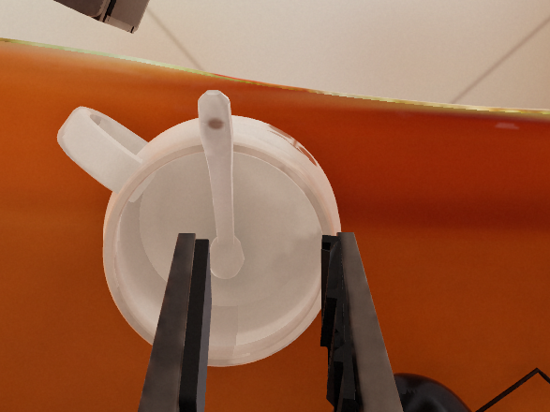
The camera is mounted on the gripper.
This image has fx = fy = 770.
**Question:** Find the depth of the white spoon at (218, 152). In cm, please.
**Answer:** 24.0

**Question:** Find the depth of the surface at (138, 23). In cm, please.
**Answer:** 67.2

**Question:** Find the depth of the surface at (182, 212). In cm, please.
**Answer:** 32.5

